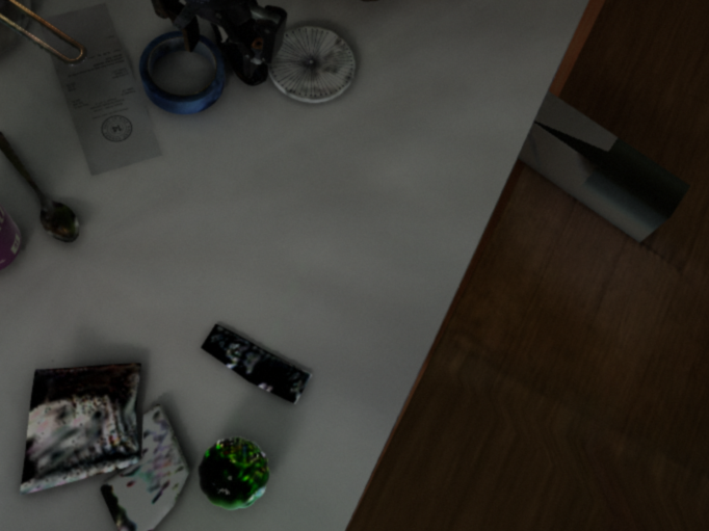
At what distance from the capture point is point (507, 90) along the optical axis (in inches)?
37.32

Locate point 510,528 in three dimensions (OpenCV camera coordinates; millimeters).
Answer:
(296, 498, 1484)

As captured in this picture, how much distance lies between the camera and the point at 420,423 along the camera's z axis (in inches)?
60.42

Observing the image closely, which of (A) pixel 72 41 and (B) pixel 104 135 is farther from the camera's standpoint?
(B) pixel 104 135

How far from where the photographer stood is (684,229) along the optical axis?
1758mm

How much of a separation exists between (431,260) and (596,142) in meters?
0.924

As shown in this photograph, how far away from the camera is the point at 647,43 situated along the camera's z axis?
1.928 metres

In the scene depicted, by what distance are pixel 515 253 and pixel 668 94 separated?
1.942 feet

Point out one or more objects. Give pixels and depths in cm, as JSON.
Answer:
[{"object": "grey block", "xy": [570, 149], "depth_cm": 163.2}, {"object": "small utensil", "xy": [66, 232], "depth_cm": 81.2}, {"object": "dark strip", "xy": [260, 366], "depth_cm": 78.8}, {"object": "paper receipt", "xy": [99, 104], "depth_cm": 87.5}, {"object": "blue ring", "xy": [203, 97], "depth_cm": 86.6}, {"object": "folded wrapper", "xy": [141, 492], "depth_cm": 72.9}]

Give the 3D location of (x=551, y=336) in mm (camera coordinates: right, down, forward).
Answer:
(409, 147, 1631)

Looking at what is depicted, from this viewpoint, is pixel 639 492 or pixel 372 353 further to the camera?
pixel 639 492

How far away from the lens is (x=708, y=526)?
1.531 meters

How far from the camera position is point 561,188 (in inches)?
69.03

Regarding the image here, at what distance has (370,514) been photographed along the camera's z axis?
1.462 meters

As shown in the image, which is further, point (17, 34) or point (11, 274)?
point (17, 34)

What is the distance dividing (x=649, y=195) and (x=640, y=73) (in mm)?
435

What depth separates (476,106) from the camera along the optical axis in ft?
3.066

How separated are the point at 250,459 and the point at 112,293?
9.10 inches
